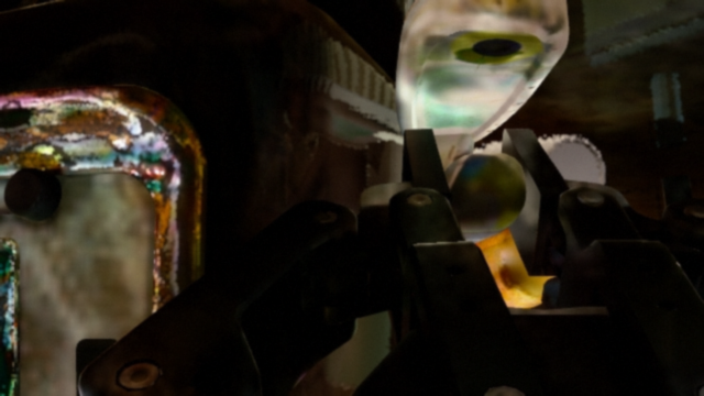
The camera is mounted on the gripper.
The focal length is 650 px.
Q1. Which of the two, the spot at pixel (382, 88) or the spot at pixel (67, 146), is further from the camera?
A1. The spot at pixel (382, 88)

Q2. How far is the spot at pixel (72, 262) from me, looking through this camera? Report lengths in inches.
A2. 5.9 inches

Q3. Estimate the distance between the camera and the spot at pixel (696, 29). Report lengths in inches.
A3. 8.0 inches

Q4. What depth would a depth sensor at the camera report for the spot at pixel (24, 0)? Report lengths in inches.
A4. 7.1 inches

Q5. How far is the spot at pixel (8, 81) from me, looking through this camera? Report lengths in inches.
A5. 6.3 inches

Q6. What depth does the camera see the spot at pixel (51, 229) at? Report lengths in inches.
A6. 6.0 inches

